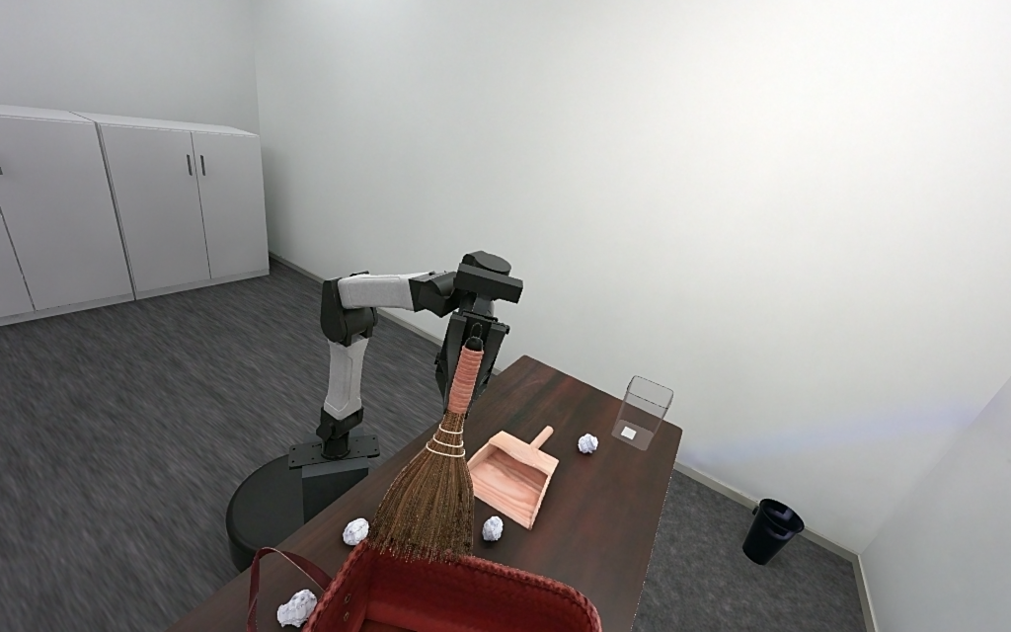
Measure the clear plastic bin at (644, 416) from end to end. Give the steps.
Actual size ≈ 19.8 cm
Endpoints: (625, 443), (655, 383)
Size in the image = sqrt((655 - 625)^2 + (443 - 383)^2) = 67 px
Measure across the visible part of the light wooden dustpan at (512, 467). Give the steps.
Actual size ≈ 18.4 cm
Endpoints: (476, 453), (548, 481)
Size in the image = sqrt((548 - 476)^2 + (481 - 453)^2) = 77 px
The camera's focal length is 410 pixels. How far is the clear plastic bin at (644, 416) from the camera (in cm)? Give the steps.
Distance = focal length * actual size / size in the image = 410 * 19.8 / 67 = 121.2 cm
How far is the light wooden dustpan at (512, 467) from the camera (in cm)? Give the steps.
Distance = focal length * actual size / size in the image = 410 * 18.4 / 77 = 98.0 cm
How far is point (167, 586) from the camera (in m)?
1.283
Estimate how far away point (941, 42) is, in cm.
130.1
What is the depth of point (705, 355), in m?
1.952
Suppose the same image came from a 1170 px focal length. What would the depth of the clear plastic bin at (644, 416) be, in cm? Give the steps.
Distance = focal length * actual size / size in the image = 1170 * 19.8 / 67 = 345.8 cm
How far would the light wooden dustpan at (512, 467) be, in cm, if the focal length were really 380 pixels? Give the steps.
Distance = focal length * actual size / size in the image = 380 * 18.4 / 77 = 90.8 cm
